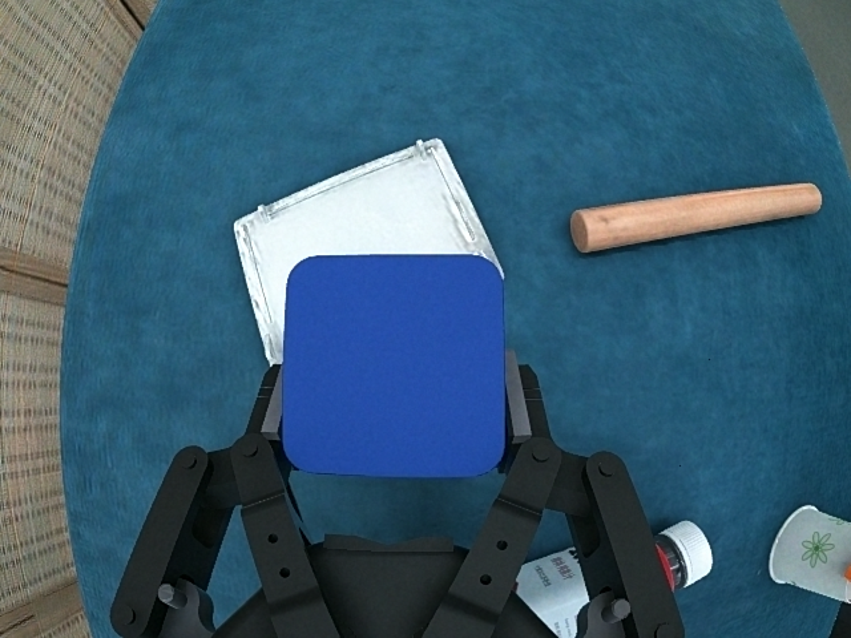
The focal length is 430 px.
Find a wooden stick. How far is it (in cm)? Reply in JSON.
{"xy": [672, 221], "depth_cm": 23.1}
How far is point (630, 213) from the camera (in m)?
0.230
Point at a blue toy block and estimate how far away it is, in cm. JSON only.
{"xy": [402, 404], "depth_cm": 10.9}
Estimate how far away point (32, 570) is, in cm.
35.3
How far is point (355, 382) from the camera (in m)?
0.109
